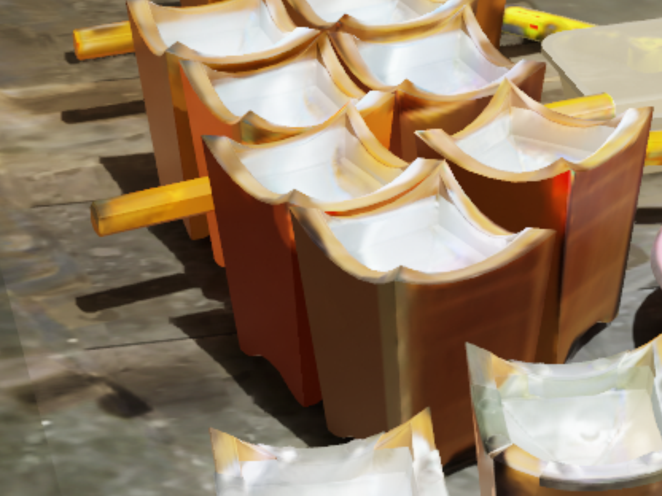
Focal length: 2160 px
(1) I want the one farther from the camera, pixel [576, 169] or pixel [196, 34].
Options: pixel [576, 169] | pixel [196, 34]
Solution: pixel [196, 34]
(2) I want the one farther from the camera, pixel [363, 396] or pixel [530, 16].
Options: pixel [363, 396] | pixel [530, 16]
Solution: pixel [530, 16]
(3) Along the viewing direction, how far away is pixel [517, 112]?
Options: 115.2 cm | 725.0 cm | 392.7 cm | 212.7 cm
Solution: 115.2 cm
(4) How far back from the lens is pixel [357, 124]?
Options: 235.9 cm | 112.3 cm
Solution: 112.3 cm
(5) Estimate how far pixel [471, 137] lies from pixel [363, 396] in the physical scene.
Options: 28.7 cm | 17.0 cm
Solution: 17.0 cm
